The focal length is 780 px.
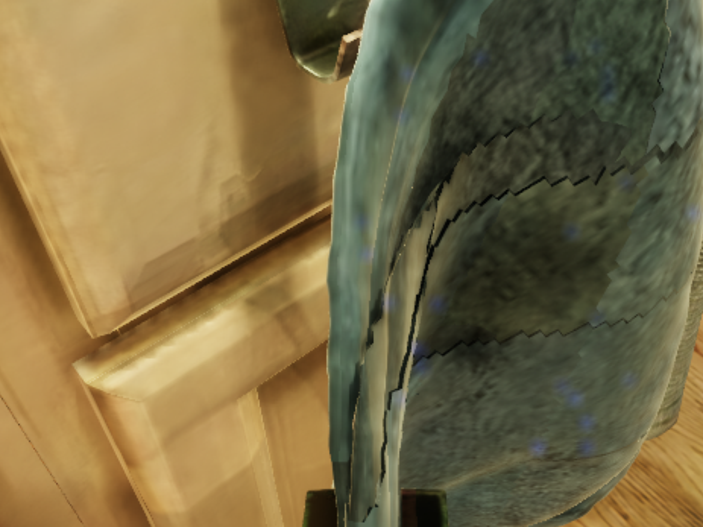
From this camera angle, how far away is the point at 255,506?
35.2 cm

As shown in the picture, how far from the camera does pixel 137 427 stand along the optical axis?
0.265 m

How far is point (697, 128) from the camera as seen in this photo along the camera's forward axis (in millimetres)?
133

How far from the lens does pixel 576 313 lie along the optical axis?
6.23 inches

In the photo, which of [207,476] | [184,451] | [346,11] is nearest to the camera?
[346,11]

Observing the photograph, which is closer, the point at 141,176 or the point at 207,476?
the point at 141,176

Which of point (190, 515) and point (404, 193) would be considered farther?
point (190, 515)

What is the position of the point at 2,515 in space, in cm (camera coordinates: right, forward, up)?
(-11.8, 27.2, -8.6)

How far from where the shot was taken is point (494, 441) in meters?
0.197

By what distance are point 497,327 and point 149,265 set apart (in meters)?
0.104

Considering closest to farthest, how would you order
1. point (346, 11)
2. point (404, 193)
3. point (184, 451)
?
point (404, 193) < point (346, 11) < point (184, 451)

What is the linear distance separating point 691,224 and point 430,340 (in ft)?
0.187

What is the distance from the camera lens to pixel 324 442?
38.3cm

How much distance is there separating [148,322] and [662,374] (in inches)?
6.29

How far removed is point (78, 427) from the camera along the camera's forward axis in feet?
0.893

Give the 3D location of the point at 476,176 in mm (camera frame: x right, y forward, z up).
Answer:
(20, 122, 14)

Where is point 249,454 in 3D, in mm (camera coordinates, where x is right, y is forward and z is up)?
(-41, 322, -78)

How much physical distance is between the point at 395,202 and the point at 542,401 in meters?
0.093

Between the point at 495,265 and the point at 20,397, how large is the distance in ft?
0.555

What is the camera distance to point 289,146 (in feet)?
0.744

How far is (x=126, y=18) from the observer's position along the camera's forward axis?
17.0 centimetres

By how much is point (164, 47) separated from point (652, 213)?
0.113m

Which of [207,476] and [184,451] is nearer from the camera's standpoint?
[184,451]
